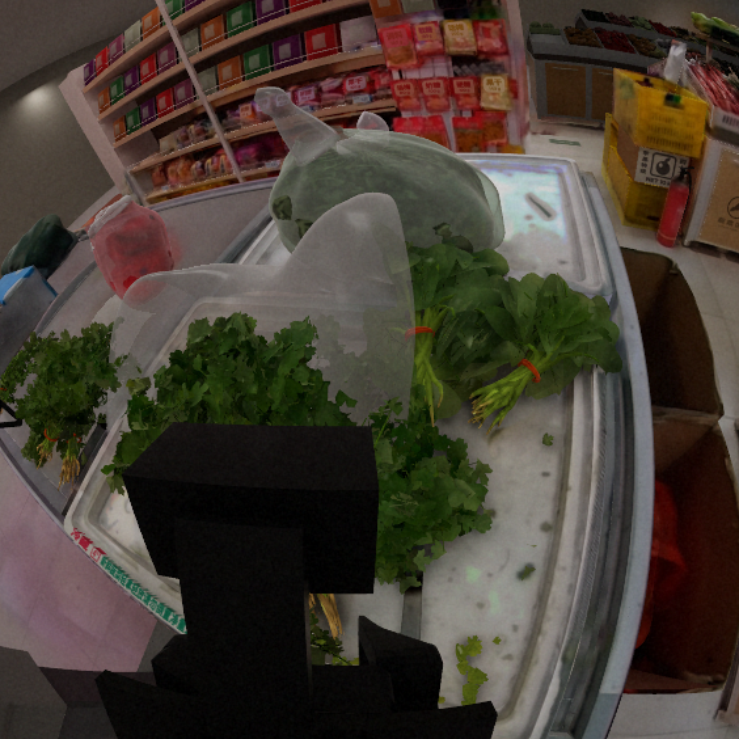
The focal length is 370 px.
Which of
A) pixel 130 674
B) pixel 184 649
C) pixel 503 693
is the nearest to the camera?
pixel 184 649

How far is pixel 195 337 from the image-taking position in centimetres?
31.8

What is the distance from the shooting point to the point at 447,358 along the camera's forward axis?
0.378 metres

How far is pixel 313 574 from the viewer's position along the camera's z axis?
0.185ft

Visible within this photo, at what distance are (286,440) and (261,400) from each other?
0.260 meters

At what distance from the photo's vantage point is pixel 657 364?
0.786 m

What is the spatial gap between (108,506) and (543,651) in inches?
21.11

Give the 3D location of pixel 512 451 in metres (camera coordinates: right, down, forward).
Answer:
(0.144, 0.082, 0.346)

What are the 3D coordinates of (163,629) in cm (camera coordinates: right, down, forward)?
(-62.5, 80.9, 81.7)

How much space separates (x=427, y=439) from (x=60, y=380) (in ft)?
1.702

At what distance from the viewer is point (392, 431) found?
30.0cm

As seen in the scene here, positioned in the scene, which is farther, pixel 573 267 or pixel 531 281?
pixel 573 267

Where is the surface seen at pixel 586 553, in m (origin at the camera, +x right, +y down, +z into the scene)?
(0.182, 0.152, 0.245)

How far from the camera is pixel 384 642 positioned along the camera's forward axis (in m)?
0.096

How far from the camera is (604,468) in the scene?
28.3 centimetres

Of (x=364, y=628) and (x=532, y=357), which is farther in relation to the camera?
(x=532, y=357)

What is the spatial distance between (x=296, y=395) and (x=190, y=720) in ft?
0.804

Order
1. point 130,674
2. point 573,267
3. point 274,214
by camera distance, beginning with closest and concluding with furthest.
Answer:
point 274,214, point 573,267, point 130,674

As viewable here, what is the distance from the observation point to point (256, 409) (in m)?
0.308

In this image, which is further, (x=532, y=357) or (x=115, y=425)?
(x=115, y=425)

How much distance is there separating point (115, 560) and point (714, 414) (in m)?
0.941

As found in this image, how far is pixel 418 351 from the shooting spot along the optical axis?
34.7 centimetres

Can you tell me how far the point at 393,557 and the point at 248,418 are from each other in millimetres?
181
